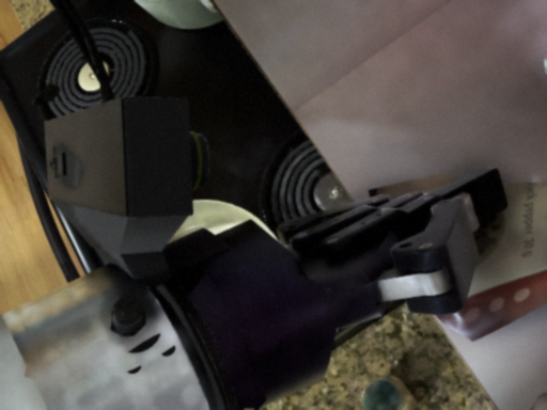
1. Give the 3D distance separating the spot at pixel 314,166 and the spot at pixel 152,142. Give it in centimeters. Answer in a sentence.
A straight line from the spot at pixel 314,166 to the spot at pixel 152,142 would be 83.3 centimeters long.
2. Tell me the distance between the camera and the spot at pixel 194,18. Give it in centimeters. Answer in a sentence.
Measured from the camera, the spot at pixel 194,18 is 113.6 centimeters away.
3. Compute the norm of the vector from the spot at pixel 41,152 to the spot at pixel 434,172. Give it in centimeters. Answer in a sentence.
In the real scene, the spot at pixel 41,152 and the spot at pixel 434,172 are separated by 95.3 centimeters, point to point.
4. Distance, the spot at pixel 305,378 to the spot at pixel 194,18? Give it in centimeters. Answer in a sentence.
The distance from the spot at pixel 305,378 to the spot at pixel 194,18 is 92.6 centimeters.
